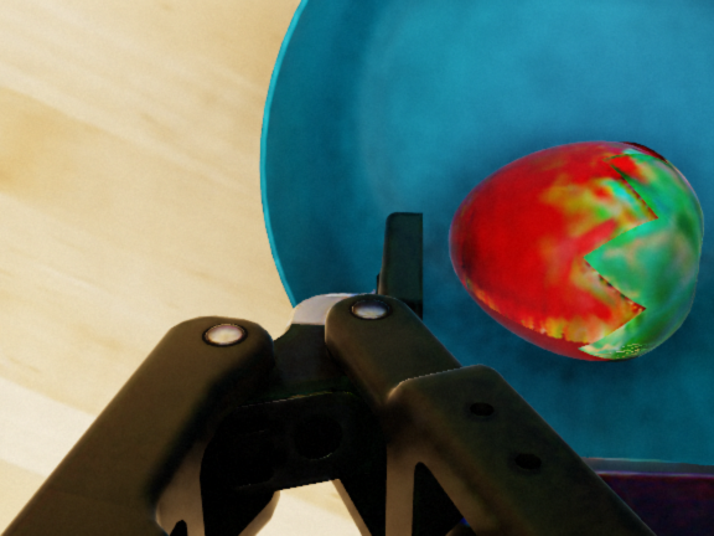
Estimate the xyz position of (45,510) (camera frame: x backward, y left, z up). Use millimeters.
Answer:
(-86, 29, -23)

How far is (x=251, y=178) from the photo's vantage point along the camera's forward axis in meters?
0.222

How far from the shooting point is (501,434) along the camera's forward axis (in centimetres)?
8.8

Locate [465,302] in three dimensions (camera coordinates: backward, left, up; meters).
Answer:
(-0.205, -0.024, -0.008)

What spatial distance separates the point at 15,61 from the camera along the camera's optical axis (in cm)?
21.4

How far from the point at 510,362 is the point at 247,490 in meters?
0.092

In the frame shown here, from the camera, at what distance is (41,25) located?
210 mm

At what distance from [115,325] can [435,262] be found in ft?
0.298

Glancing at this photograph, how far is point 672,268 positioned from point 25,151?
0.500 ft

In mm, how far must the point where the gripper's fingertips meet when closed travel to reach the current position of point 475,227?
20

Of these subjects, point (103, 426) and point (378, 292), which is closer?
point (103, 426)

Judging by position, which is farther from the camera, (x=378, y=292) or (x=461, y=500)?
(x=378, y=292)

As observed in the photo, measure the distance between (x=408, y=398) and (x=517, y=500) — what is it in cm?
1.9

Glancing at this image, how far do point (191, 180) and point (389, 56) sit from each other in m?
0.064

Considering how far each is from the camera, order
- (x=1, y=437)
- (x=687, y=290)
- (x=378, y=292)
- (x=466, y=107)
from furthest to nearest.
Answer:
(x=1, y=437), (x=466, y=107), (x=687, y=290), (x=378, y=292)

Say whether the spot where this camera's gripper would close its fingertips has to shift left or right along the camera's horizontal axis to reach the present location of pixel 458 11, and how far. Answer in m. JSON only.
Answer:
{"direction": "left", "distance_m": 0.021}

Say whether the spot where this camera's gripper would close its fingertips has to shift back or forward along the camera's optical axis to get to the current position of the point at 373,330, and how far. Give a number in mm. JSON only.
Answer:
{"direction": "back", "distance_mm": 53}

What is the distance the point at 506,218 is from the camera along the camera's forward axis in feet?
0.546

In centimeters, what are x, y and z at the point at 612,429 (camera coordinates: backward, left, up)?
(-18.1, -5.1, -3.2)

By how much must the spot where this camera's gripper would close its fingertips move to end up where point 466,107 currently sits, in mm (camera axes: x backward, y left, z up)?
(-22, 19, 31)

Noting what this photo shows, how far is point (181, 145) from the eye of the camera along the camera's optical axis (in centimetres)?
22.0

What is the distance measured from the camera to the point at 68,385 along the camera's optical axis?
25.0cm

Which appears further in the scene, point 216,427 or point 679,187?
point 679,187

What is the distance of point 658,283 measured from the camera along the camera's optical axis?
6.20 inches

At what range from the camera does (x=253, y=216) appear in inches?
8.91

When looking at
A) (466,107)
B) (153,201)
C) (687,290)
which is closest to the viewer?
(687,290)

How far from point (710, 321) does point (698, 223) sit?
3.8cm
